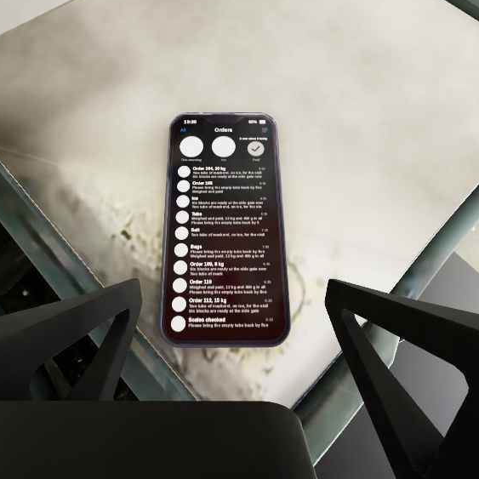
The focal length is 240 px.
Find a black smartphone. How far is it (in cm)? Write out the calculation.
Location: (237, 250)
Endpoints: (224, 112), (224, 347)
Size in the image = 347 - 112 = 235 px
Actual size: about 14.8 cm
Distance from the camera = focal length * actual size / size in the image = 240 * 14.8 / 235 = 15.1 cm
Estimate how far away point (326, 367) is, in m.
0.134
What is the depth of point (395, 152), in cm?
16.7
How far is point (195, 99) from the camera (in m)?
0.178
